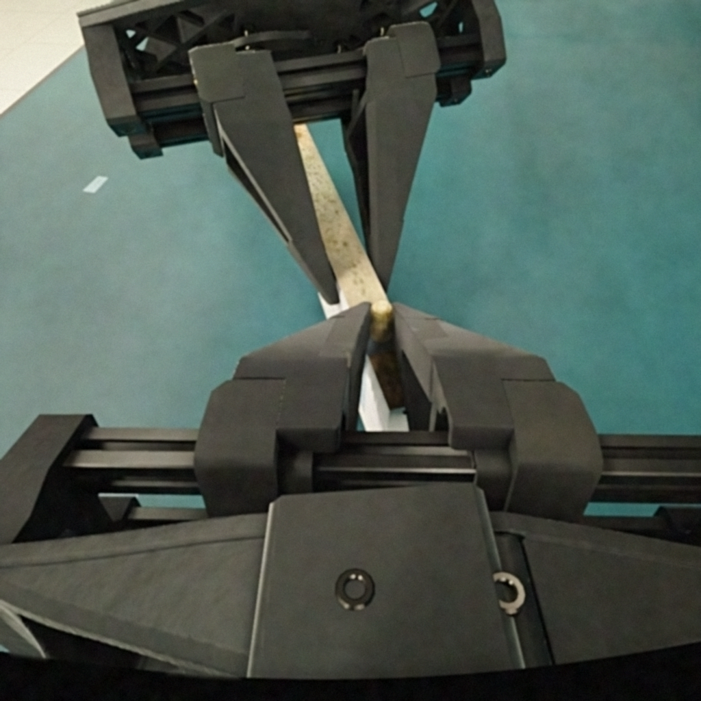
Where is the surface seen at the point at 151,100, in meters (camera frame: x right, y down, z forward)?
(-0.068, -0.086, 0.157)

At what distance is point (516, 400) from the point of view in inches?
3.47

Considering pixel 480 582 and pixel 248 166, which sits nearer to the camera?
pixel 480 582

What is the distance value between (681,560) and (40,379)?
0.26 metres

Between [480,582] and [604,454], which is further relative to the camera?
[604,454]

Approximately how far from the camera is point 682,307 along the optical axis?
10.02 inches

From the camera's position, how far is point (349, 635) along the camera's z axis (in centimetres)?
4.6

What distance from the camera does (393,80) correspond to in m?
0.16

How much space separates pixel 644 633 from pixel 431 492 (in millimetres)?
29

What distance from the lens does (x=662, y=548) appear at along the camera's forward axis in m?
0.06

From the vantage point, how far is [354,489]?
0.297 feet

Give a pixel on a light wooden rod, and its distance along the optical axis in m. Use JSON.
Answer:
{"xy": [382, 331], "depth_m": 0.167}

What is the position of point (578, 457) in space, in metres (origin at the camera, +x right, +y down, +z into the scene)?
(0.040, 0.019, 0.080)

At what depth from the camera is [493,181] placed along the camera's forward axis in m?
0.33

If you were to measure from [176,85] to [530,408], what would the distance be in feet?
0.51

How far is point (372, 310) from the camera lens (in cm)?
16.2

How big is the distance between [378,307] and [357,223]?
0.15 m

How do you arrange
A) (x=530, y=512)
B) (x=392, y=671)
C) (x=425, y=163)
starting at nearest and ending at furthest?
(x=392, y=671) → (x=530, y=512) → (x=425, y=163)
